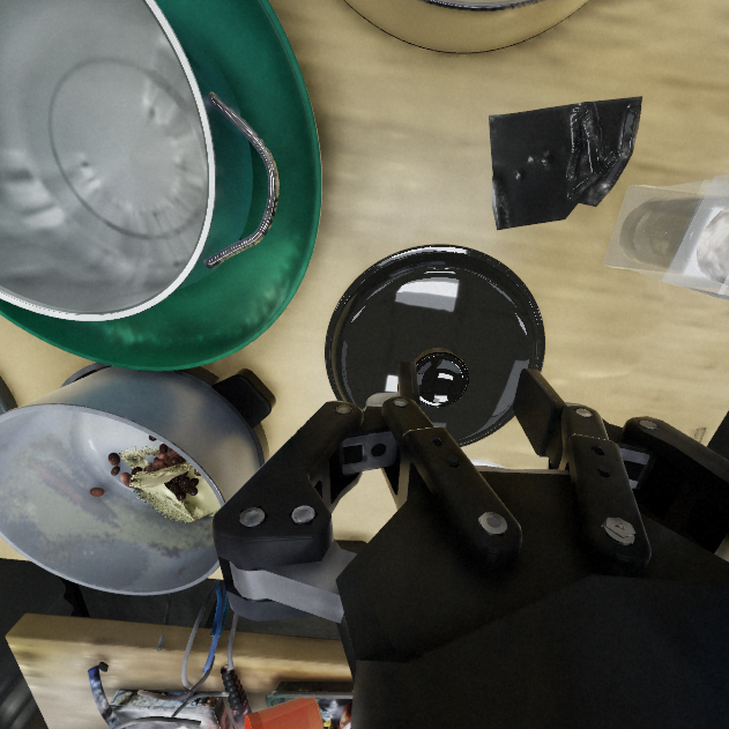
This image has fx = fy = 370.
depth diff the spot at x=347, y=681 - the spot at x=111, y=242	285 millimeters.
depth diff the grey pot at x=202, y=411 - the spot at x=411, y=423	90 millimeters.
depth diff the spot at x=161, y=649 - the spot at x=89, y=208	282 millimeters.
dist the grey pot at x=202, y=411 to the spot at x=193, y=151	120 millimeters.
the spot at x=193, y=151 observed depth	180 millimeters.
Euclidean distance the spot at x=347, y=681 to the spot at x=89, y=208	594 millimeters.
